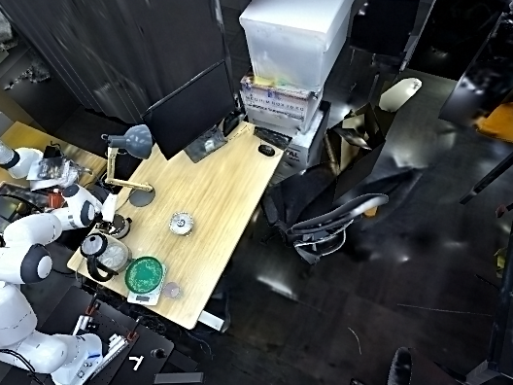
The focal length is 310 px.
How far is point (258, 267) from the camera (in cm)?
234.8
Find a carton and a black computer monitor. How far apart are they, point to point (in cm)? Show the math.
Carton: at (290, 112), depth ≈ 194.5 cm
Black computer monitor: at (179, 109), depth ≈ 153.4 cm
Offset across the image ≈ 59.0 cm
Depth offset = 194.5 - 153.4 = 41.1 cm
Distance = sqrt(offset across the image^2 + depth offset^2) = sqrt(59.0^2 + 41.1^2) = 71.9 cm
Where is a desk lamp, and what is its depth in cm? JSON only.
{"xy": [137, 147], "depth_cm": 134.9}
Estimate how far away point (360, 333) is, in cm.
211.8
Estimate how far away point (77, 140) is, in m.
2.963
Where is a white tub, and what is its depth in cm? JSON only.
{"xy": [290, 1], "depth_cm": 155.3}
